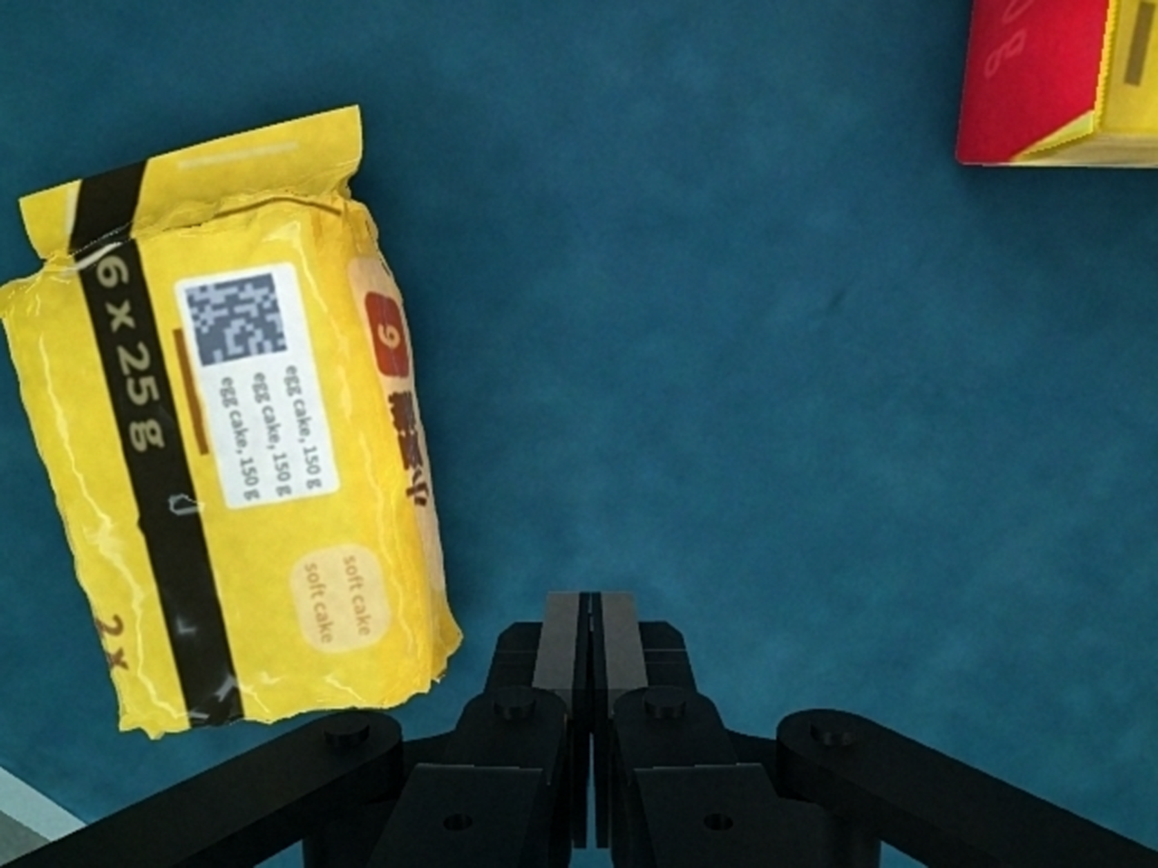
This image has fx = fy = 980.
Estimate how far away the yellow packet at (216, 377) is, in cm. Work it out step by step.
Actual span: about 14.5 cm
Edge pixels: (166, 153), (293, 716)
Apparent span = sqrt((293 - 166)^2 + (716 - 153)^2) = 577 px
Distance from the camera = focal length * actual span / apparent span = 980 * 14.5 / 577 = 24.6 cm
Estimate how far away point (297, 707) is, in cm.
24.6
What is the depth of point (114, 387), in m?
0.228
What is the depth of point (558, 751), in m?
0.105
